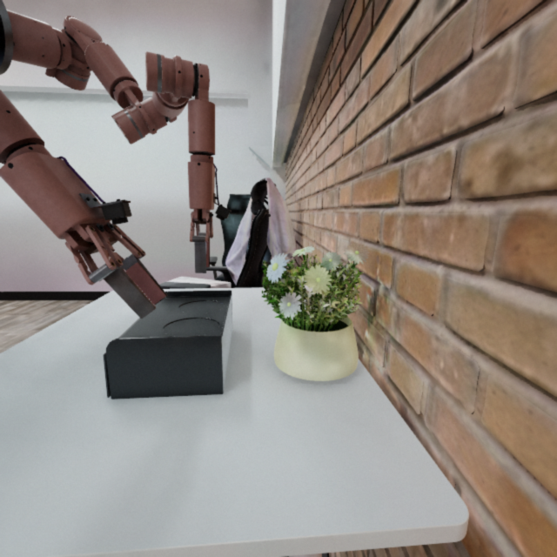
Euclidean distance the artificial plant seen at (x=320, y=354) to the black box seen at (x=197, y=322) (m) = 0.196
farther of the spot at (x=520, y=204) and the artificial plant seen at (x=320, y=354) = artificial plant seen at (x=320, y=354)
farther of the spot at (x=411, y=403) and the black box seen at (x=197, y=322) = black box seen at (x=197, y=322)
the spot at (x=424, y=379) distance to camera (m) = 0.346
